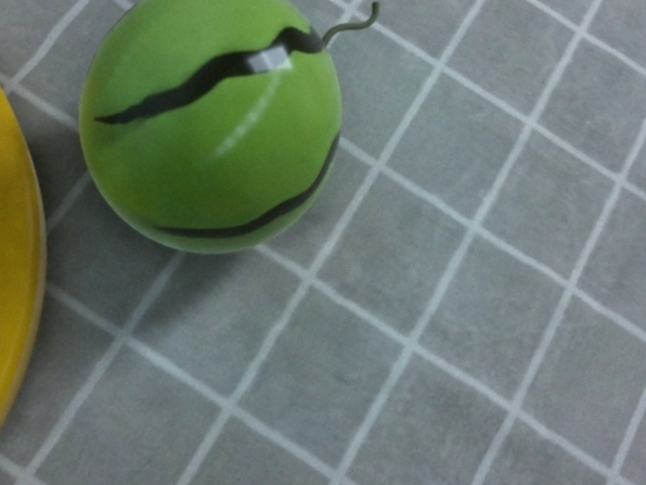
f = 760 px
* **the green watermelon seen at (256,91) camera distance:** 182mm
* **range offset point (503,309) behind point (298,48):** 68mm
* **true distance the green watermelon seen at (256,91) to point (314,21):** 104mm
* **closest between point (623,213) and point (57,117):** Point (57,117)
